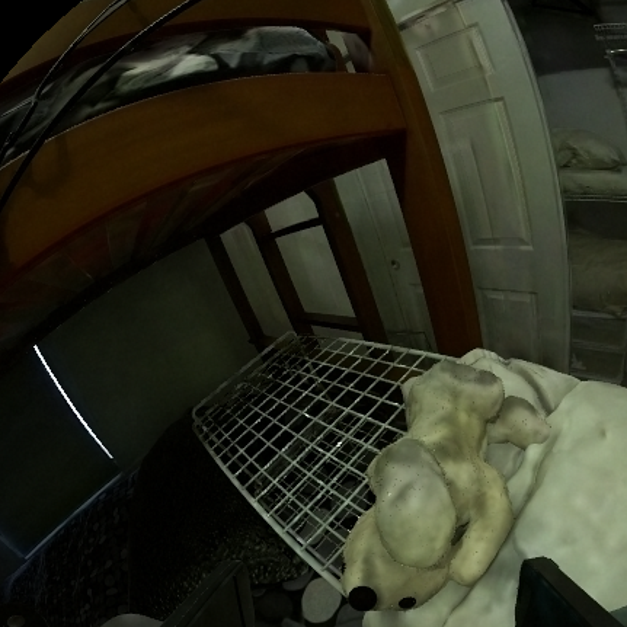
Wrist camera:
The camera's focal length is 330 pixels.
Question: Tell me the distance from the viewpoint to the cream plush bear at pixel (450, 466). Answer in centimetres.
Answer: roughly 15.7cm

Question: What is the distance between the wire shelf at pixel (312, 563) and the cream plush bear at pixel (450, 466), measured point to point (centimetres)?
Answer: roughly 13.1cm

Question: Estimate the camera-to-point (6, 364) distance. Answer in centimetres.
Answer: roughly 80.8cm

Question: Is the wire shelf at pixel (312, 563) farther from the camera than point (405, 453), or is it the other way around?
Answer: the wire shelf at pixel (312, 563)

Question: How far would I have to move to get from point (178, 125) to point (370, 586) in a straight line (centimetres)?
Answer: roughly 35.8cm

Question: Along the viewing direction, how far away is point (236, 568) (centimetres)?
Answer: roughly 5.7cm

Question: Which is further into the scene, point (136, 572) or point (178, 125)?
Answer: point (136, 572)

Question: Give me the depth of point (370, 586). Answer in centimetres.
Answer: roughly 11.5cm

